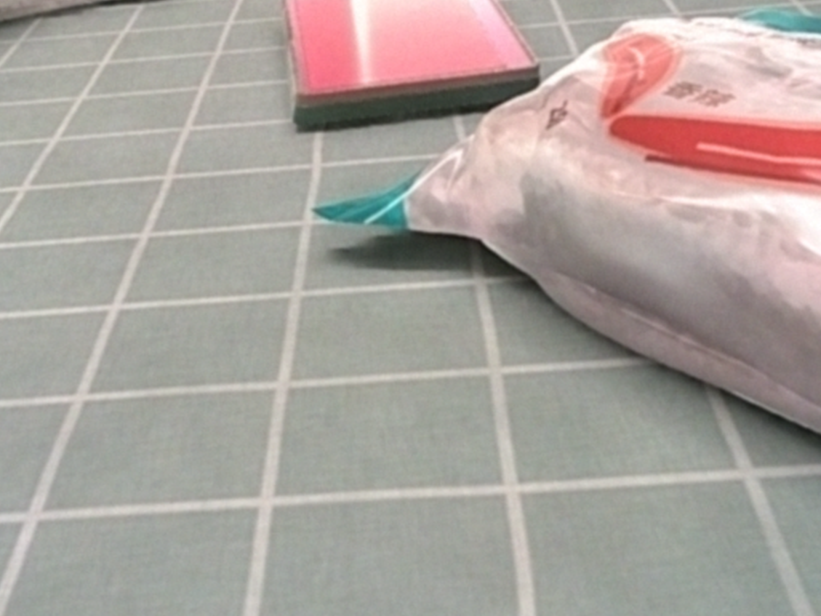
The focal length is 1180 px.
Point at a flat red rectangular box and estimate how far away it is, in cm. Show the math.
Pixel: (394, 61)
Opposite edges: (286, 59), (518, 30)
Apparent size = sqrt((518 - 286)^2 + (59 - 30)^2) = 234 px
True size: about 8.5 cm
Distance = focal length * true size / apparent size = 1180 * 8.5 / 234 = 42.9 cm
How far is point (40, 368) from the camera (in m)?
0.281
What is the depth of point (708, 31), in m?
0.308
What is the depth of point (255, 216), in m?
0.343
